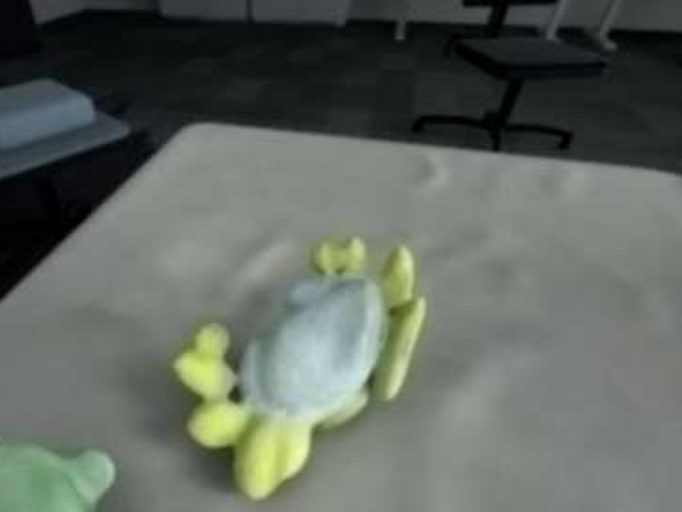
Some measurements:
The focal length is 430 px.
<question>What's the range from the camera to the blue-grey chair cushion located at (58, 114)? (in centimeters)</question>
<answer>103.2 centimeters</answer>
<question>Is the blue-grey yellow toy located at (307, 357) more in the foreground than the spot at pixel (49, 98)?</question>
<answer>yes</answer>
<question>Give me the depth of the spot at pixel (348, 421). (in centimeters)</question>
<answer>21.8 centimeters</answer>
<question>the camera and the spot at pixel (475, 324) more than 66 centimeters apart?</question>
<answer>no</answer>
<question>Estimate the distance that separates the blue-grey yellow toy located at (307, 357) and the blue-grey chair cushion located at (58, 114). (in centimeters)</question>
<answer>121.0 centimeters</answer>
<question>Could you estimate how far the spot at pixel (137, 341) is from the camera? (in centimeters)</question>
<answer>23.3 centimeters</answer>
